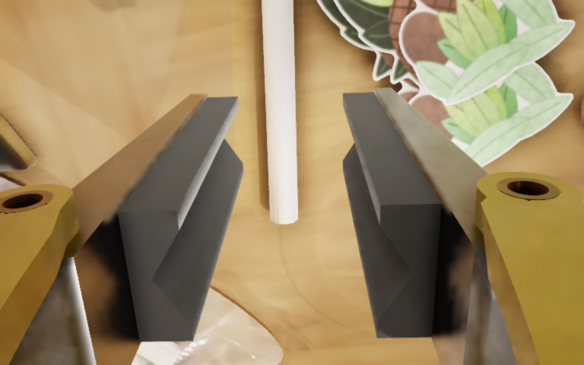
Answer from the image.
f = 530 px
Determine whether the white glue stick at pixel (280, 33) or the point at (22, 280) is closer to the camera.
I'd say the point at (22, 280).
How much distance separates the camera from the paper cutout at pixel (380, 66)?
About 7.4 in from the camera.
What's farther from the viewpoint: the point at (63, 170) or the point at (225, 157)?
The point at (63, 170) is further.
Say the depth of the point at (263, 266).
Roughly 8.7 in.
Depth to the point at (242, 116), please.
8.0 in.
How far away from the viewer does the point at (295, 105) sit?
Approximately 7.7 in.
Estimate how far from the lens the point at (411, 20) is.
It's 7.1 in away.
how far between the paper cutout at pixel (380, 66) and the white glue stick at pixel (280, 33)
Roughly 1.5 in.
